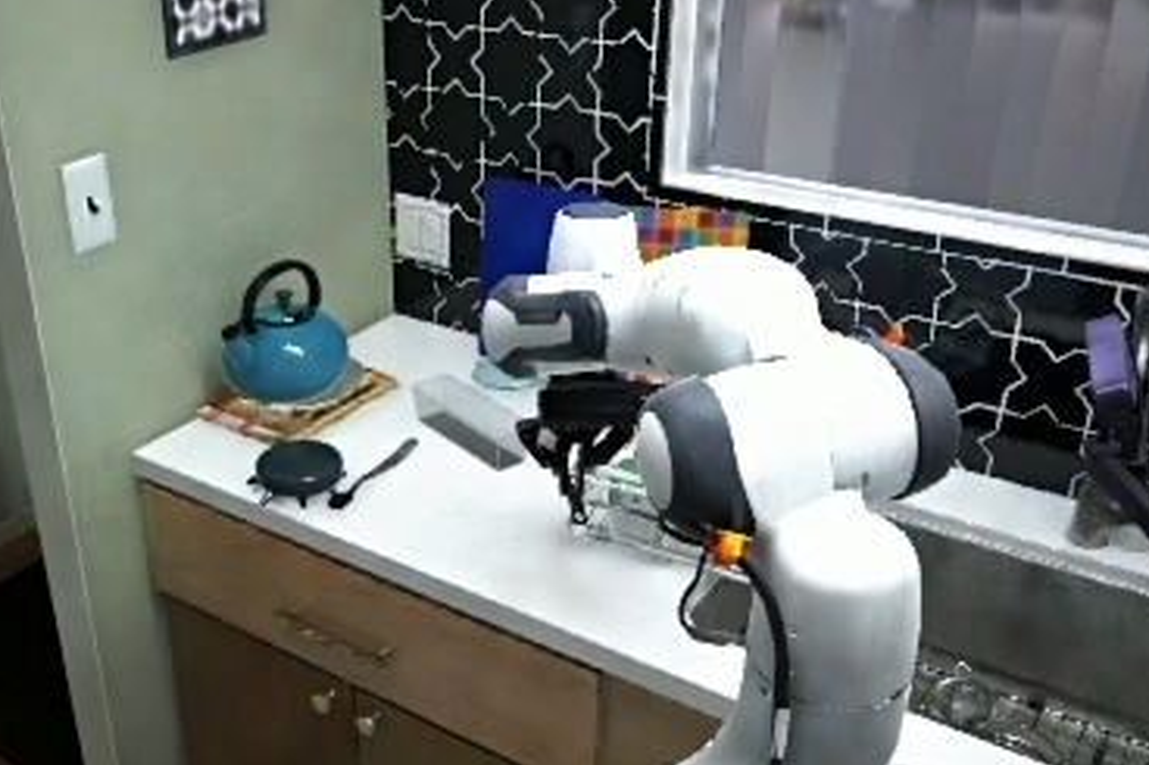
The width of the blue kettle @ (313, 351) is 0.6 ft.
